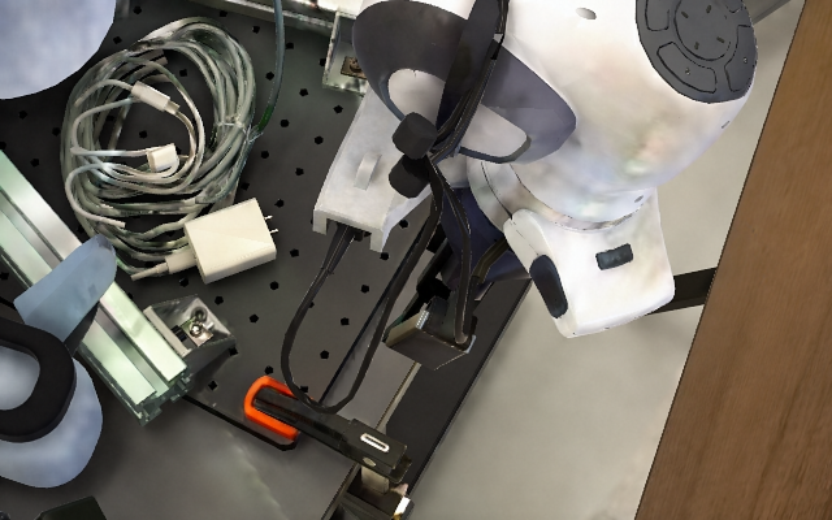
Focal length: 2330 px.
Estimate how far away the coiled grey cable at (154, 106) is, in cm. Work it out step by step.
Real span ≈ 12.3 cm
Endpoints: (84, 75), (250, 149)
Apparent span = √((250 − 84)² + (149 − 75)²) = 182 px
Distance from the camera = focal length × real span ÷ apparent span = 2330 × 12.3 ÷ 182 = 157.5 cm
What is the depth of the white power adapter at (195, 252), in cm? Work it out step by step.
Real span ≈ 9.0 cm
Endpoints: (131, 276), (267, 227)
Apparent span = √((267 − 131)² + (276 − 227)²) = 145 px
Distance from the camera = focal length × real span ÷ apparent span = 2330 × 9.0 ÷ 145 = 144.6 cm
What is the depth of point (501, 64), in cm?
105.4
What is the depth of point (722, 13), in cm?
106.1
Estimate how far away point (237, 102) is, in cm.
149.1
